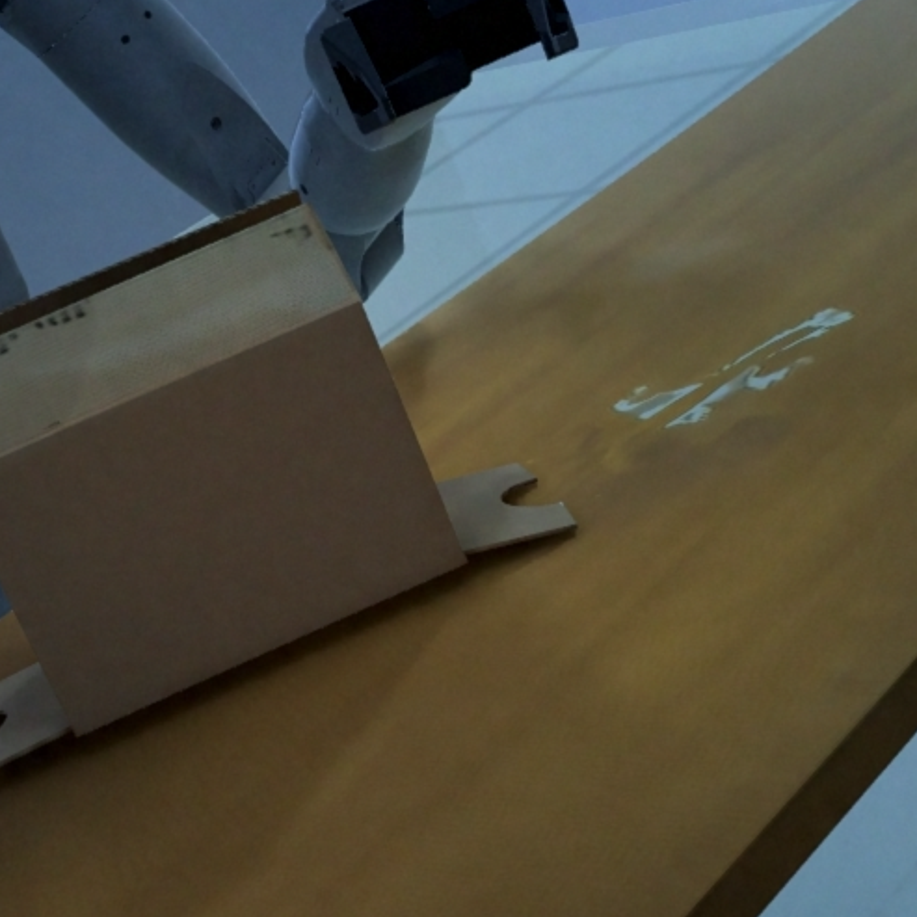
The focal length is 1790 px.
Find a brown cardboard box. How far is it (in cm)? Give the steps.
Pixel: (166, 460)
Edge pixels: (108, 266), (269, 650)
Apparent size = √((269 − 108)² + (650 − 266)²) = 416 px
Physical size ≈ 20.2 cm
Depth = focal length × physical size ÷ apparent size = 1790 × 20.2 ÷ 416 = 86.9 cm
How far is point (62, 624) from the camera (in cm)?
82.5
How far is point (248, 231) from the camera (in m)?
0.821
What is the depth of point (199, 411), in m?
0.810
